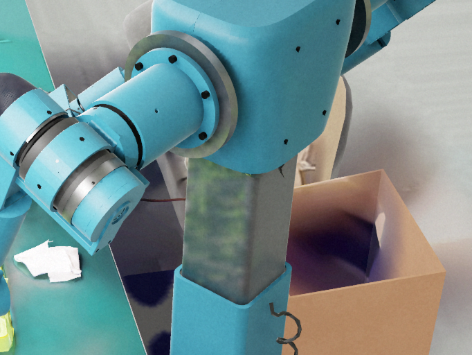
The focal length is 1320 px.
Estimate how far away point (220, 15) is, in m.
1.69
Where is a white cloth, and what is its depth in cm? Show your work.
Position in the image: (37, 263)
Edges: (24, 264), (78, 257)
Size in the image = √((78 − 24)² + (264 − 257)²) = 54 px
True size ≈ 9.1 cm
Depth = focal length × true size ÷ size in the image = 1320 × 9.1 ÷ 54 = 222.4 cm
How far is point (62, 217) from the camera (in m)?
1.62
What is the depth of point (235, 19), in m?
1.69
